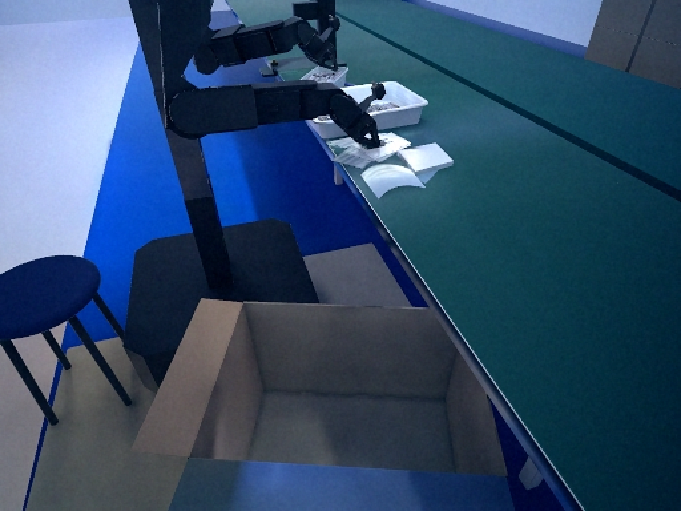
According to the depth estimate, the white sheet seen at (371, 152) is 1.06m from the camera.
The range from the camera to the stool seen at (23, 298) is 1.12m.
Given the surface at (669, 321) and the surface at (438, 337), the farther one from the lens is the surface at (438, 337).
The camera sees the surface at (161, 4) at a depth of 0.74m.
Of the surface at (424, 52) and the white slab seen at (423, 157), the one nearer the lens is the white slab seen at (423, 157).
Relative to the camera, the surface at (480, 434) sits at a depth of 0.93m.
